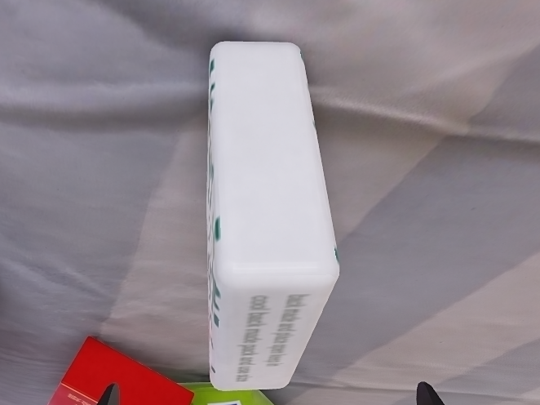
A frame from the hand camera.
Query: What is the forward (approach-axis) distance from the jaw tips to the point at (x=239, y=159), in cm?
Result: It's 1.1 cm.
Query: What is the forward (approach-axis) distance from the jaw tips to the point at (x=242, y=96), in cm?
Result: It's 2.4 cm.
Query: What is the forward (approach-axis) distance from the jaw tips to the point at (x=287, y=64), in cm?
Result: It's 3.2 cm.
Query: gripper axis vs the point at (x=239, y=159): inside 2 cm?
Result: No
